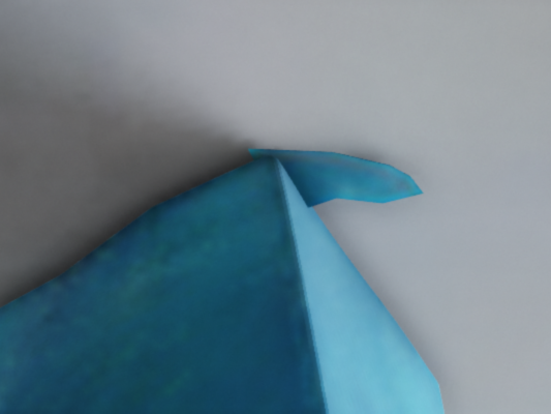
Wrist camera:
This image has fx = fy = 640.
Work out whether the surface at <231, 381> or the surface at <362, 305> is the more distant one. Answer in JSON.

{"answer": "surface at <362, 305>"}

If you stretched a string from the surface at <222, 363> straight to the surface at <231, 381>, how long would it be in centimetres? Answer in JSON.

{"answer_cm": 0.5}

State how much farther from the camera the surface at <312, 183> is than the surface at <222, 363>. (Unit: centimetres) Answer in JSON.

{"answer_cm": 4.4}

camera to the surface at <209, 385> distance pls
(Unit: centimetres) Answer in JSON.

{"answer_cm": 9.7}

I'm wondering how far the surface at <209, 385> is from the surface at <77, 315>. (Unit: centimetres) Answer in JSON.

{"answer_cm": 5.2}

